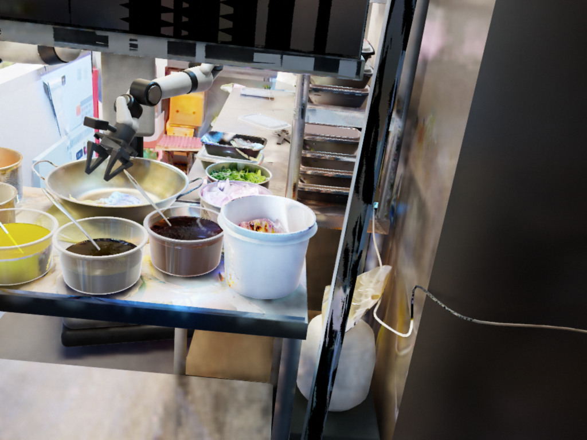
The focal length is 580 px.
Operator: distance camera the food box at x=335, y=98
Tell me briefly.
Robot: Looks like 1.5 m.
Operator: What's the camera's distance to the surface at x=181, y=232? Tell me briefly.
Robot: Approximately 1.3 m.
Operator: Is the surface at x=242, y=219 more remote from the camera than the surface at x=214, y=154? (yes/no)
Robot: No.
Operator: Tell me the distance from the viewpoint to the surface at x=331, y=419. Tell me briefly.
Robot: The surface at x=331, y=419 sits about 1.5 m away.
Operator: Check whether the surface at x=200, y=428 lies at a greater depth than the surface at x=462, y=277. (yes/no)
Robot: Yes.
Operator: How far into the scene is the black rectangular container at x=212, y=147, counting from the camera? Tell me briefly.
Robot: Depth: 1.8 m.
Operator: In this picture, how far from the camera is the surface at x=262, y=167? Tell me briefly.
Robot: Its depth is about 1.6 m.
